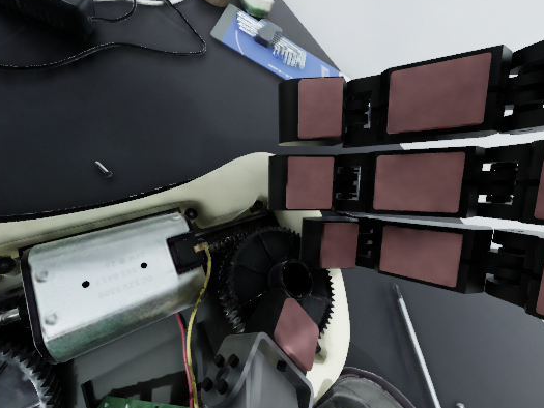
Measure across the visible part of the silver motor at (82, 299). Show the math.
True size ≈ 4.8 cm
Endpoints: (56, 240), (102, 344)
Apparent size = √((102 − 56)² + (344 − 240)²) = 114 px
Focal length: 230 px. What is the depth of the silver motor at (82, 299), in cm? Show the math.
Depth = focal length × true size / apparent size = 230 × 4.8 / 114 = 9.7 cm
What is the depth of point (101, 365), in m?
0.109
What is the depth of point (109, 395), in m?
0.112
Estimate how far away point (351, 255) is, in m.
0.122
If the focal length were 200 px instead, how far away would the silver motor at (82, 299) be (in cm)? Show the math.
Depth = focal length × true size / apparent size = 200 × 4.8 / 114 = 8.4 cm
